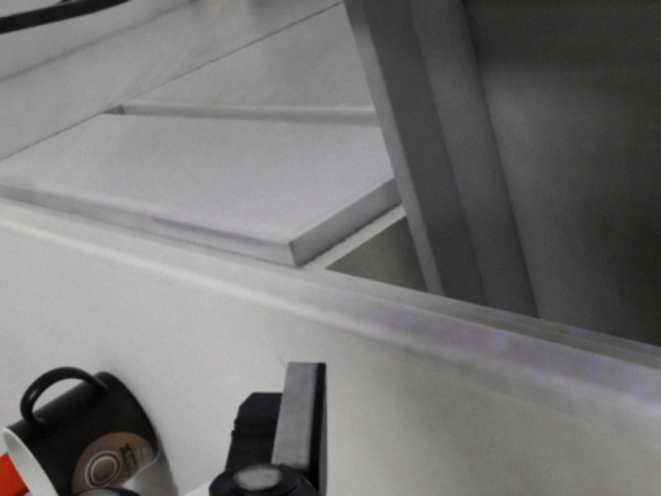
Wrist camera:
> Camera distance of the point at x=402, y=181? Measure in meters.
0.589 meters
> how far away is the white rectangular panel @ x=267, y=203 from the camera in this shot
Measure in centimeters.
66.8 centimeters
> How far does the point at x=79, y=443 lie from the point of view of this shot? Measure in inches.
28.4 inches
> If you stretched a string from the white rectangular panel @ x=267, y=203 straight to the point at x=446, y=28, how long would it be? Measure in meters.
0.180 meters
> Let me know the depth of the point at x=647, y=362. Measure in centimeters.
39.0 centimeters
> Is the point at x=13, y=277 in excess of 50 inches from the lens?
No
